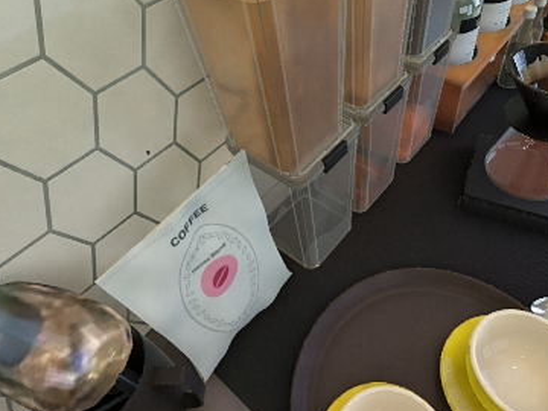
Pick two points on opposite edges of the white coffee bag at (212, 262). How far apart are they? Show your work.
Real size: about 14.3 cm
Edge pixels: (153, 328), (263, 206)
Apparent size = sqrt((263 - 153)^2 + (328 - 206)^2) = 164 px
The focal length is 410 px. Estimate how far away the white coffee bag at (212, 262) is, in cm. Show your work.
Depth = focal length * real size / apparent size = 410 * 14.3 / 164 = 35.8 cm
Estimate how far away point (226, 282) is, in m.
0.40
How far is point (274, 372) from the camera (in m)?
0.42
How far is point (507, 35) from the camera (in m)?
0.67
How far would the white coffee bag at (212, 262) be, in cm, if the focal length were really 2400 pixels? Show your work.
Depth = focal length * real size / apparent size = 2400 * 14.3 / 164 = 209.3 cm
